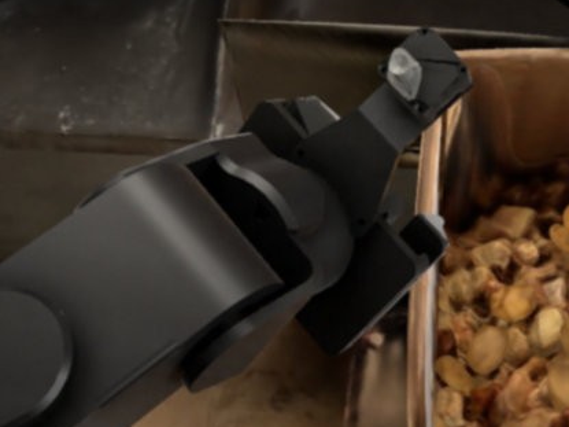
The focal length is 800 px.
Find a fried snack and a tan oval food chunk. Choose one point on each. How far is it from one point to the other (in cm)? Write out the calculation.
Fried snack: pixel (492, 352), depth ~ 54.7 cm
Tan oval food chunk: pixel (542, 341), depth ~ 54.4 cm
Gap across the image ~ 3.4 cm
Depth gap = 54.7 - 54.4 = 0.3 cm
Total distance = sqrt(gap across the image**2 + depth gap**2) = sqrt(3.4**2 + 0.3**2) = 3.4 cm
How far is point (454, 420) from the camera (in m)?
0.56
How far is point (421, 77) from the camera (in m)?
0.30
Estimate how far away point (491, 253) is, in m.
0.59
